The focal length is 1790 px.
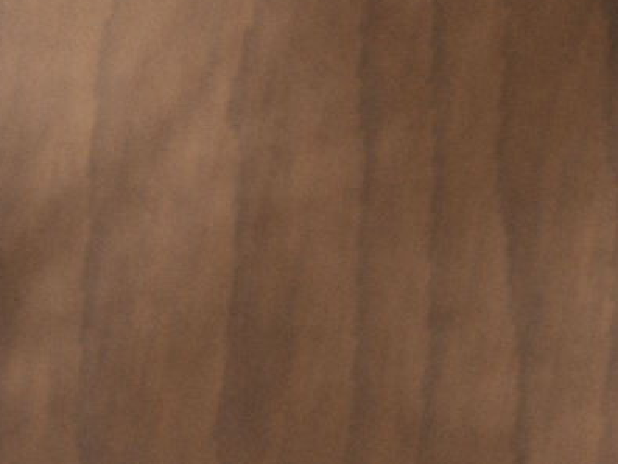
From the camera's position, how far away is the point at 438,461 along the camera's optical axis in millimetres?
103

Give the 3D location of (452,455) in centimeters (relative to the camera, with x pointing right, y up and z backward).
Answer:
(0.8, -1.3, -10.3)

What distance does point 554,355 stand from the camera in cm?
10.2

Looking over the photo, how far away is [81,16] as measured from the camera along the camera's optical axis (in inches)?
3.94

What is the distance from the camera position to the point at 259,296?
0.334ft

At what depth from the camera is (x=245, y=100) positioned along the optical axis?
0.330 ft

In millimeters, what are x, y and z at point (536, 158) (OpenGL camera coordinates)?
(13, 4, -101)

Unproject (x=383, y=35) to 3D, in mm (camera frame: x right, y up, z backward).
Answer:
(4, 11, -100)

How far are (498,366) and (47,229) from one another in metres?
0.03

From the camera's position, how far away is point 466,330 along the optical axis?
10.2cm

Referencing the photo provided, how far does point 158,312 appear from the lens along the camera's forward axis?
0.334ft

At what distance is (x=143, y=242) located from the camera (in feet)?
0.33

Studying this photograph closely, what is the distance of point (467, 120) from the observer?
0.330 ft
